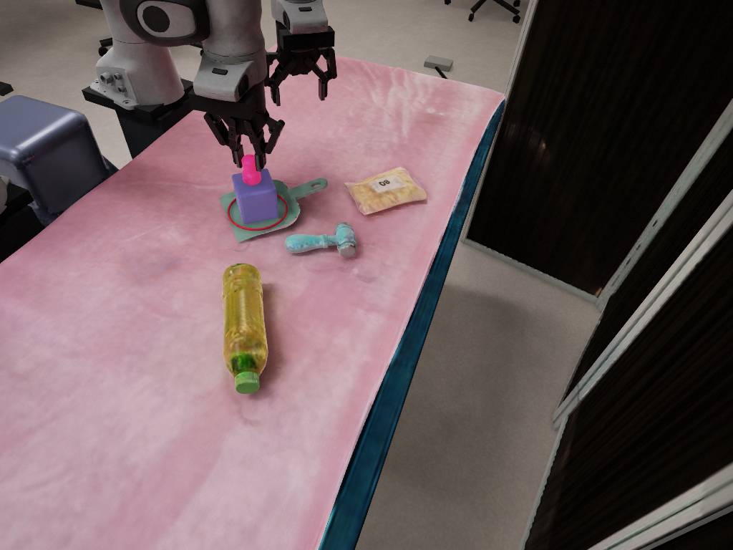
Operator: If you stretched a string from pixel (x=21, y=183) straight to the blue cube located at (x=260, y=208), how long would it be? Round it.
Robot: 0.55 m.
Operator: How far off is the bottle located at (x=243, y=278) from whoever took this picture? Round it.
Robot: 0.73 m.
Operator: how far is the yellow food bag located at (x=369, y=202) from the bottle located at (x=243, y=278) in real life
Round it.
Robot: 0.33 m.
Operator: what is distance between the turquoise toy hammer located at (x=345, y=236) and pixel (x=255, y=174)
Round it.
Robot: 0.20 m.
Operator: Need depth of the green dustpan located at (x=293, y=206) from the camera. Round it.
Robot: 0.93 m.
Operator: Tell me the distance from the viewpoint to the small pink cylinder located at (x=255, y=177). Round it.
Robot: 0.86 m.
